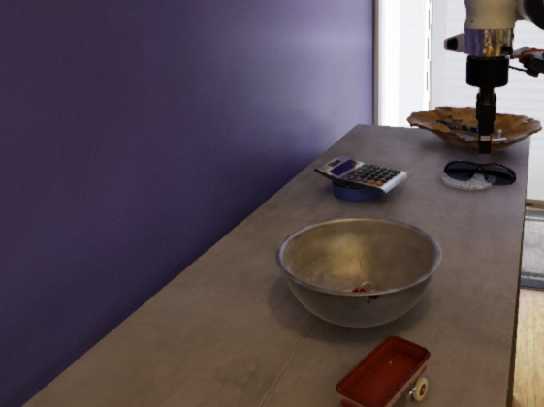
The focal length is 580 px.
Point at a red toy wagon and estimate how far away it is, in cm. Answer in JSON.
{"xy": [374, 390], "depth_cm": 54.3}
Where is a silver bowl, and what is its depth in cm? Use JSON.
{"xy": [319, 257], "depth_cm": 77.7}
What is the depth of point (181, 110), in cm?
81.4
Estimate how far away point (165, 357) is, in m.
0.637
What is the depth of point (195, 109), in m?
0.848
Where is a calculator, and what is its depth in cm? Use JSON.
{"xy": [344, 172], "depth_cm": 107.6}
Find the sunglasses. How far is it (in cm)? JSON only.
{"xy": [502, 175], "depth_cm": 110.3}
